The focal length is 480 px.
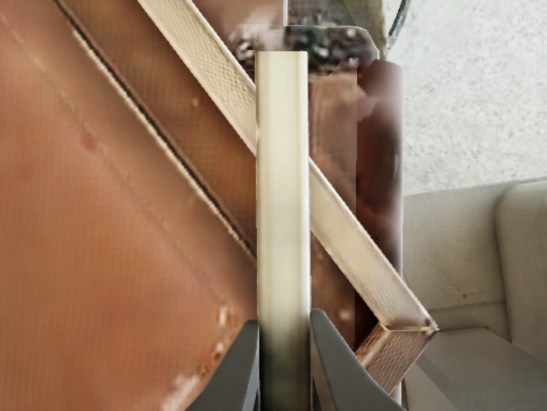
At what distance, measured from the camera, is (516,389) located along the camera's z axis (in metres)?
0.430

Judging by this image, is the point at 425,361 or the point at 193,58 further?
the point at 425,361

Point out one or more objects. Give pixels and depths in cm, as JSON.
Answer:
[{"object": "long beige bar", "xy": [287, 399], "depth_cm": 10.6}]

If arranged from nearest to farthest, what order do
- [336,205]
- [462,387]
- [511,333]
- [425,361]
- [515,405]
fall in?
[336,205] → [515,405] → [462,387] → [425,361] → [511,333]

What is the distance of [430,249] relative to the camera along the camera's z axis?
638 millimetres

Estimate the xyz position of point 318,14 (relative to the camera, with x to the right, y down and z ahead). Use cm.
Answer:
(1.4, -6.0, 15.0)

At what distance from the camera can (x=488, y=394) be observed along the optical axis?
1.408 feet

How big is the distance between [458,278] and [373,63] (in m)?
0.556

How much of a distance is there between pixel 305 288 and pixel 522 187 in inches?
23.17

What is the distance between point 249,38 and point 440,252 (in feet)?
1.826

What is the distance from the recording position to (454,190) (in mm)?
638

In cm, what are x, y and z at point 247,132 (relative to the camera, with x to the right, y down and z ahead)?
(-0.7, -2.0, 13.3)

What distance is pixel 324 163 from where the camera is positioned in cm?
14.8

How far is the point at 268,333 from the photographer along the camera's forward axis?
0.106m

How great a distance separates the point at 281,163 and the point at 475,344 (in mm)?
551

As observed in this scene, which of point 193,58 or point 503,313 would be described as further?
point 503,313

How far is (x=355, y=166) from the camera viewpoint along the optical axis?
14.5 cm

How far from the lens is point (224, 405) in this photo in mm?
74
